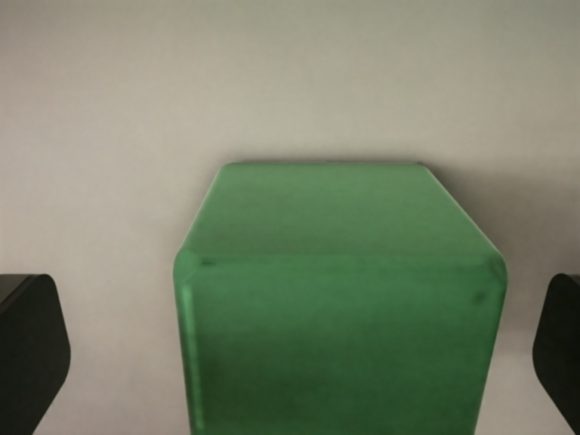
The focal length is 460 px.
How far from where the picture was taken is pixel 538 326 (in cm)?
8.4

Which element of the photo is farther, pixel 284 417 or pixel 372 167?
pixel 372 167

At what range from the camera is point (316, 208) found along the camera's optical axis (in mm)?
80

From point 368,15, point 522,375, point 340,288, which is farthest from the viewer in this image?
point 522,375

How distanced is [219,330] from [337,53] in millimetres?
63

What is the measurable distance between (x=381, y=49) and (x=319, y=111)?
0.018 metres

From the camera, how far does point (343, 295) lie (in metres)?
0.065

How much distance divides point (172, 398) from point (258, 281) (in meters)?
0.090

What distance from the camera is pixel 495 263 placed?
0.064 meters

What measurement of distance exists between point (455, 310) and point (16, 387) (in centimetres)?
6.5

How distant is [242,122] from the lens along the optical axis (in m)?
0.104

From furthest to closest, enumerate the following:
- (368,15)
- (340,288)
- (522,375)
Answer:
(522,375)
(368,15)
(340,288)

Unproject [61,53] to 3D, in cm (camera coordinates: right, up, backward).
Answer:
(-4.8, 3.5, -9.8)

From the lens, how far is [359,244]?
0.221 feet

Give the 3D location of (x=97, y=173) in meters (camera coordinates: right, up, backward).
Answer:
(-0.045, 0.010, -0.109)

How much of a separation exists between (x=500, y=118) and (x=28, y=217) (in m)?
0.113

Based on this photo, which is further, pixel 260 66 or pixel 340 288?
pixel 260 66

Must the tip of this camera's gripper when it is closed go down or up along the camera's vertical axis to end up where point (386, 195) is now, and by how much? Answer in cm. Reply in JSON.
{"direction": "up", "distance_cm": 1.9}

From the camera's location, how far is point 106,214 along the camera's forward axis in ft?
0.370

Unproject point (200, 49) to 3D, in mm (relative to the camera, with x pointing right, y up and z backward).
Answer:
(-19, 35, -98)

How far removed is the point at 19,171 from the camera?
10.9 centimetres

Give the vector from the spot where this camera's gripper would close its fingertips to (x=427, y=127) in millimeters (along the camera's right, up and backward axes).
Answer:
(29, 36, -16)

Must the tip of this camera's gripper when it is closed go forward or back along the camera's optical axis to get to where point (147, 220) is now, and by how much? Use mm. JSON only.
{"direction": "forward", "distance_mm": 25}

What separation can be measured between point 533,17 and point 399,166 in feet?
0.130

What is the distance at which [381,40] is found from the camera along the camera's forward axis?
9.7 centimetres

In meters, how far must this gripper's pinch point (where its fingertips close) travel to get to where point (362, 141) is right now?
0.039

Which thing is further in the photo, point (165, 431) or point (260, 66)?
point (165, 431)
